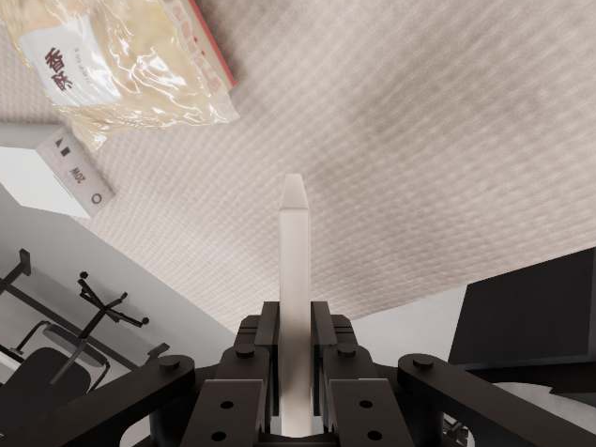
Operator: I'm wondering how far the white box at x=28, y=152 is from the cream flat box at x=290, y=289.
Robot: Just about 39.2 centimeters.
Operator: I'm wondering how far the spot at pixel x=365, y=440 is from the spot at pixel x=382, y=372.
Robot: Just about 4.2 centimeters.
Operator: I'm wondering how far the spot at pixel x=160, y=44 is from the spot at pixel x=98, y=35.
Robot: Just about 2.8 centimeters.
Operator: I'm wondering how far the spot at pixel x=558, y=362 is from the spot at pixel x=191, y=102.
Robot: Just about 35.8 centimeters.
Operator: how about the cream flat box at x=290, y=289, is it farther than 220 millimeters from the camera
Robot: no
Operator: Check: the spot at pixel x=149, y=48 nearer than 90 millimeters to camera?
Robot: no
